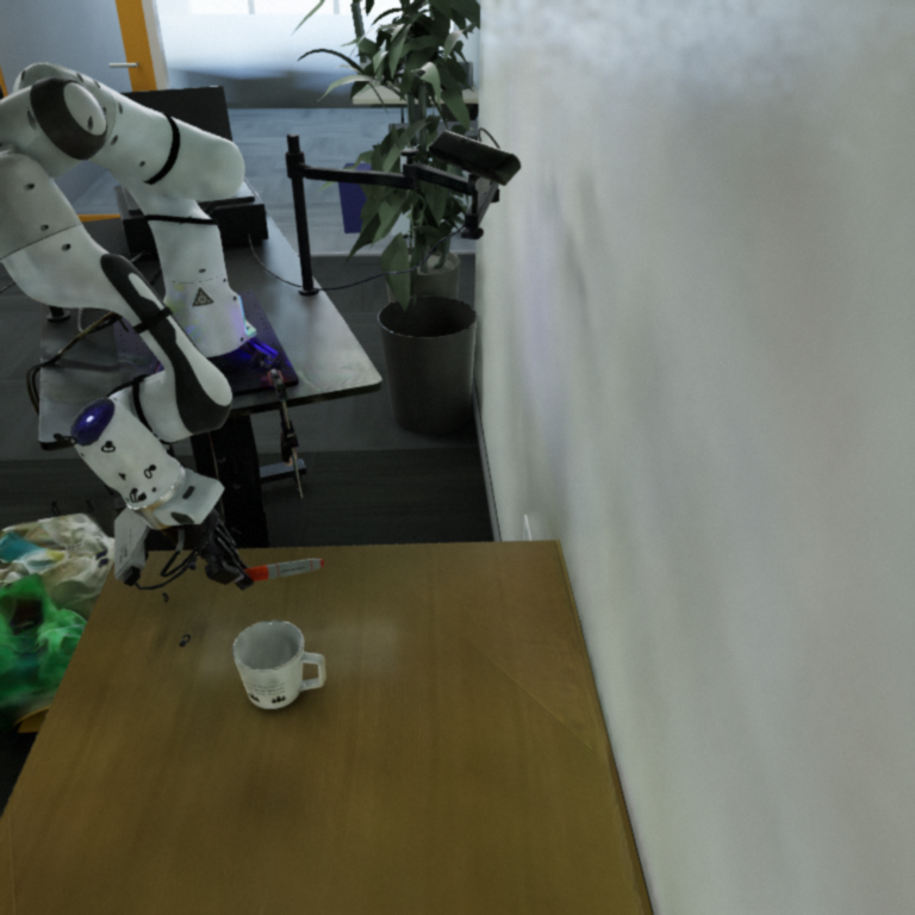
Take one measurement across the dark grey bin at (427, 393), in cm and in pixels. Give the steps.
Actual size ≈ 54.3 cm
Opposite edges: (427, 295), (427, 434)
Apparent size = 434 - 295 = 139 px
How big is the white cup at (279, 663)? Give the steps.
Actual size ≈ 11.4 cm
Opposite edges: (259, 623), (296, 697)
Apparent size = √((296 - 259)² + (697 - 623)²) = 83 px
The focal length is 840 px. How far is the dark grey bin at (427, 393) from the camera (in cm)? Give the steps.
Depth = focal length · actual size / apparent size = 840 · 54.3 / 139 = 328.1 cm
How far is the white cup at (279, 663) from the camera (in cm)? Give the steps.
Depth = focal length · actual size / apparent size = 840 · 11.4 / 83 = 115.4 cm
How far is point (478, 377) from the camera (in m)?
3.161
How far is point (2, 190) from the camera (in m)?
1.026
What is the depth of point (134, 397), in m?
1.134
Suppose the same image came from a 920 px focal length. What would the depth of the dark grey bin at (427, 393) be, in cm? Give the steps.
Depth = focal length · actual size / apparent size = 920 · 54.3 / 139 = 359.4 cm
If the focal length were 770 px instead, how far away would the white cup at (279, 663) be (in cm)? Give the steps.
Depth = focal length · actual size / apparent size = 770 · 11.4 / 83 = 105.8 cm
